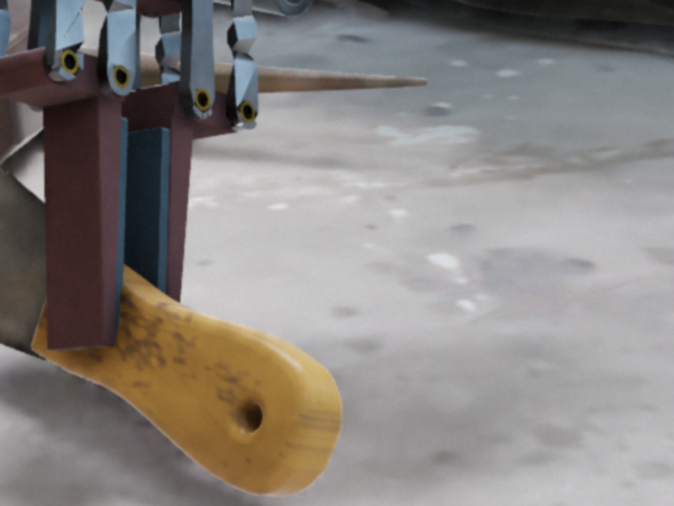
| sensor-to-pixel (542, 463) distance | 54 cm |
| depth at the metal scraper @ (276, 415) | 49 cm |
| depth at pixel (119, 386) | 53 cm |
